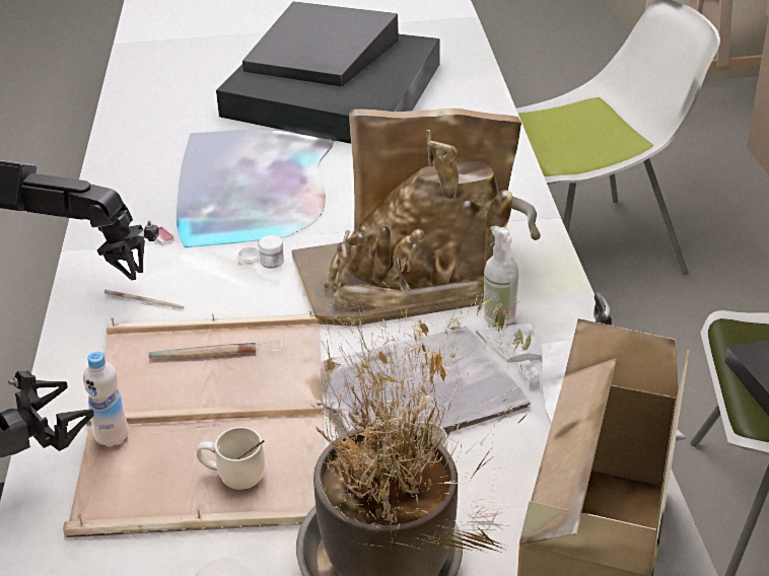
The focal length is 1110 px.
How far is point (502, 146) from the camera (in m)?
2.43
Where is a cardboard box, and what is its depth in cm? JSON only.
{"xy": [617, 517], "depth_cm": 189.0}
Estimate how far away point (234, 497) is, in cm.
199.3
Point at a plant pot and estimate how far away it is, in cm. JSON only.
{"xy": [393, 481], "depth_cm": 175.0}
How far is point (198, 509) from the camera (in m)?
1.93
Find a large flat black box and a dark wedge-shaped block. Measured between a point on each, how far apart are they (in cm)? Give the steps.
Large flat black box: at (252, 101), depth ~ 314.8 cm
Dark wedge-shaped block: at (311, 49), depth ~ 326.0 cm
Gap in the image plane ~ 23.6 cm
Depth gap = 326.0 - 314.8 = 11.2 cm
Straight-line distance = sqrt(gap in the image plane**2 + depth gap**2) = sqrt(23.6**2 + 11.2**2) = 26.1 cm
